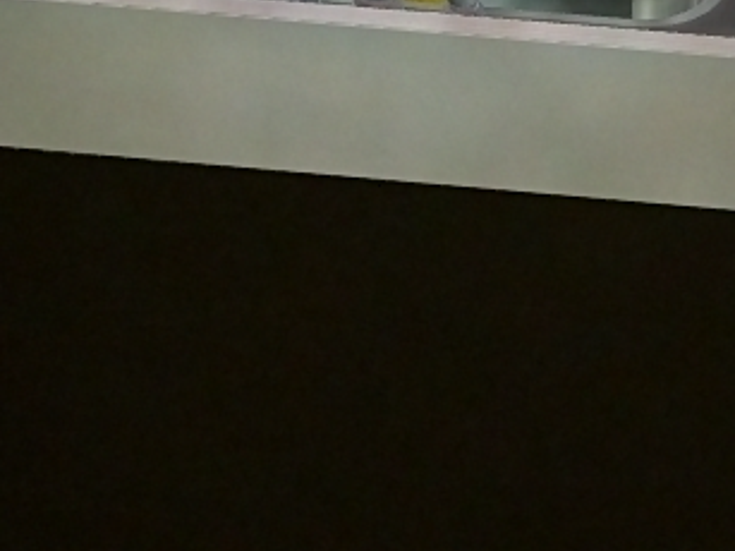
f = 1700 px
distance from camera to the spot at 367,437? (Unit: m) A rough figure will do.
1.14

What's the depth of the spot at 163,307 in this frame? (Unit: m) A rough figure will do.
1.08

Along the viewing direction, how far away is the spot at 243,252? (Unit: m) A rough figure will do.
1.04

